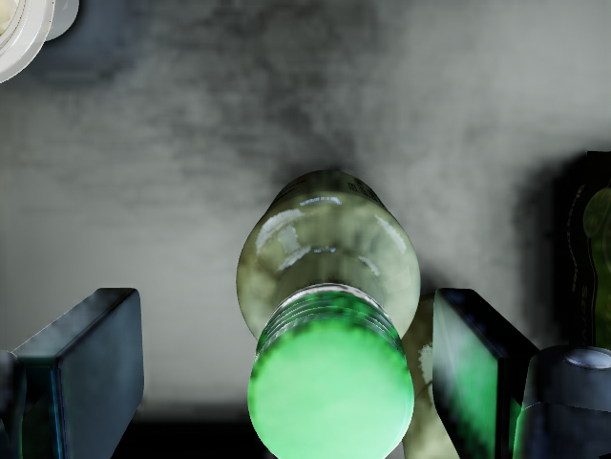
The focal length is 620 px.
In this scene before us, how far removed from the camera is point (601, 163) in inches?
9.06

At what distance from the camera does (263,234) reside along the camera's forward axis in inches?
5.97

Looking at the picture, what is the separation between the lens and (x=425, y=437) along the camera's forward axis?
16.3cm

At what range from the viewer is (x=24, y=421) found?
2.71 inches

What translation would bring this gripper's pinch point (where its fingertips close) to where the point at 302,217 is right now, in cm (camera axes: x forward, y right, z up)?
(3.4, 0.3, 2.2)

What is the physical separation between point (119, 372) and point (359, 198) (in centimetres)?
7.8

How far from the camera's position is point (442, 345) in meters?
0.104

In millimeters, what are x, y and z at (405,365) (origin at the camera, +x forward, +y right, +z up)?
(92, 15, -20)

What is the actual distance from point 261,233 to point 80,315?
0.065 metres

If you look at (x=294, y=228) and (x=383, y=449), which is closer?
(x=383, y=449)

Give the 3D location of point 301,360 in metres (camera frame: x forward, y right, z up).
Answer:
(0.091, -0.001, -0.019)

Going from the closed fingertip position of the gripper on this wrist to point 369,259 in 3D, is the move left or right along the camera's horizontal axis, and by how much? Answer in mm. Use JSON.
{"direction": "right", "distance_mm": 18}

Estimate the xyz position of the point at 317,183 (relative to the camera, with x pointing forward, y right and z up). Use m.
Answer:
(0.185, 0.004, 0.014)

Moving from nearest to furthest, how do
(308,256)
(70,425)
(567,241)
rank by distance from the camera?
(70,425) → (308,256) → (567,241)

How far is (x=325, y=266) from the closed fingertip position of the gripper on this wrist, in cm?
1.9

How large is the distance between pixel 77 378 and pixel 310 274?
0.179ft

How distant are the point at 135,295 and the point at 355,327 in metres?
0.041

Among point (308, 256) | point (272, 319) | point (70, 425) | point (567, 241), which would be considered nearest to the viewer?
point (70, 425)

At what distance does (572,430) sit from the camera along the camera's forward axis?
0.041 metres

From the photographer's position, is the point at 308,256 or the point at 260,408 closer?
the point at 260,408

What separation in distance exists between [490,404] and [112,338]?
56mm

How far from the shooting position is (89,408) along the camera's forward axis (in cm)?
8.4

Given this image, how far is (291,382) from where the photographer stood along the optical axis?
0.091 m

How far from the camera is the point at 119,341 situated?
9.9 cm

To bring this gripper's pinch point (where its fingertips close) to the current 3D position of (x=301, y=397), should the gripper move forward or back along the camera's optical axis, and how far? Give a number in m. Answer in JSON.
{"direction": "back", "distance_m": 0.023}

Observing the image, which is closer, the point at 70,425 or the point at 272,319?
the point at 70,425

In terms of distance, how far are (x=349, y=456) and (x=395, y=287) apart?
5.9cm
